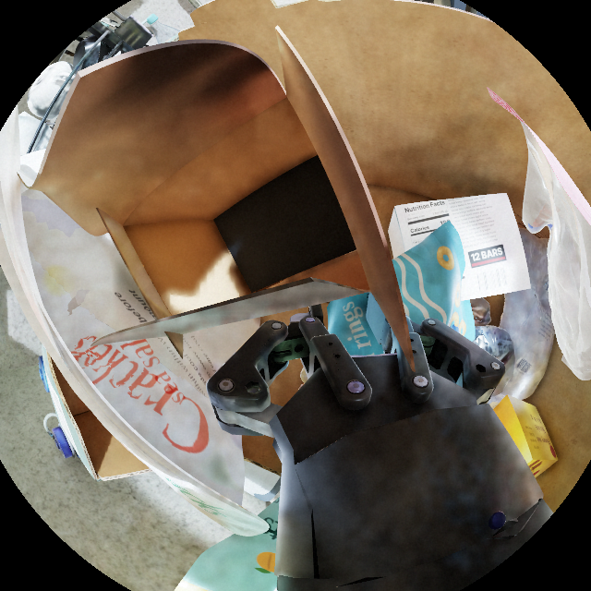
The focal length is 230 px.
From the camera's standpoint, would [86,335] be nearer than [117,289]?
Yes

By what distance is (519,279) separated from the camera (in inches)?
6.47

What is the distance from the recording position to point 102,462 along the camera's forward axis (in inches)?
5.25

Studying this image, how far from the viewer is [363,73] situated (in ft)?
0.37

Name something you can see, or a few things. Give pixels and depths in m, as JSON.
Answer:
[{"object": "open carton", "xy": [247, 168], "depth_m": 0.132}, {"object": "white carton", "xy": [494, 214], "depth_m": 0.175}, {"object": "plastic zip bag", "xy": [536, 200], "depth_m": 0.139}]

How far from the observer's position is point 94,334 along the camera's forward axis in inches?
4.75

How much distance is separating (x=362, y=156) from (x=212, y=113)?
242 mm

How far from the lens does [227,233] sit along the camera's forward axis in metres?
0.22

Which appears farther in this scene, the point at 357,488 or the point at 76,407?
the point at 76,407

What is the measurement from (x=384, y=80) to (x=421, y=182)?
177 mm

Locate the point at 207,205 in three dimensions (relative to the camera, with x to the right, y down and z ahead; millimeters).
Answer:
(-74, -75, 176)

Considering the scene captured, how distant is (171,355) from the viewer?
0.19 meters

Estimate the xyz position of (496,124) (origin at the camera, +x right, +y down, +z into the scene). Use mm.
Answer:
(164, -140, 101)

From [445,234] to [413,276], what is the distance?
2.73 inches

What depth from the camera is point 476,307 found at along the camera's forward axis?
0.791 ft

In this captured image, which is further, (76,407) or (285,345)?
(76,407)

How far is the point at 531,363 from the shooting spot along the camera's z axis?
20.2cm
